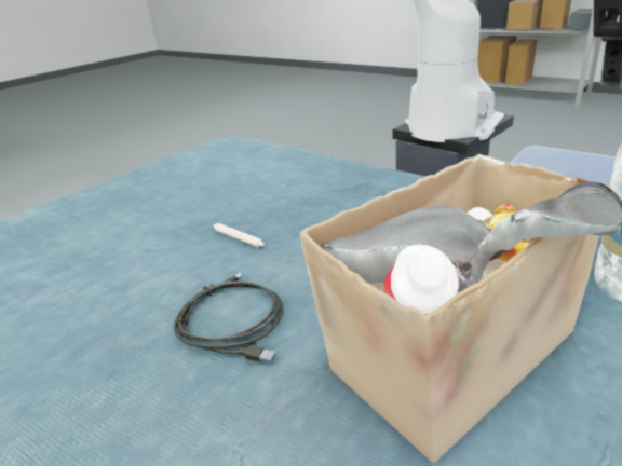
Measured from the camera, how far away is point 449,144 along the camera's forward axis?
87.5 centimetres

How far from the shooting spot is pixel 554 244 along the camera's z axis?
0.328 meters

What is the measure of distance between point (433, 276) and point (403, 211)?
16.1 cm

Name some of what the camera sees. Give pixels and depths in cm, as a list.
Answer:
- cardboard box [394,354]: 30.4 cm
- black cable [258,353]: 45.4 cm
- cream stick [234,233]: 65.9 cm

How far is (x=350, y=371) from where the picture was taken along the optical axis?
39.7 cm

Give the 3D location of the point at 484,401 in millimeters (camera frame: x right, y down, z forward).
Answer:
(137, 133, 362)

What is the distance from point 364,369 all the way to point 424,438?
0.218 feet

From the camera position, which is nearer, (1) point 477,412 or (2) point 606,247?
(1) point 477,412

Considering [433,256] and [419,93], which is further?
[419,93]

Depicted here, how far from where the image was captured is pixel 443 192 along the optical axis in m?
0.443

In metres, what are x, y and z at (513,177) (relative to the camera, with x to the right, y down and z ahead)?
(0.194, -0.053, 0.436)

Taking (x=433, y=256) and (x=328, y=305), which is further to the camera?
(x=328, y=305)

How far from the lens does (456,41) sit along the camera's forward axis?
31.66 inches

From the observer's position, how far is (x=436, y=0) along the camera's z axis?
2.590 feet

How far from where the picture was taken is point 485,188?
0.467 meters

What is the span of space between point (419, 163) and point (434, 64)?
0.192 meters

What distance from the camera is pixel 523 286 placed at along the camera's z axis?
0.317m

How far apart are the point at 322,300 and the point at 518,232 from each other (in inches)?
6.17
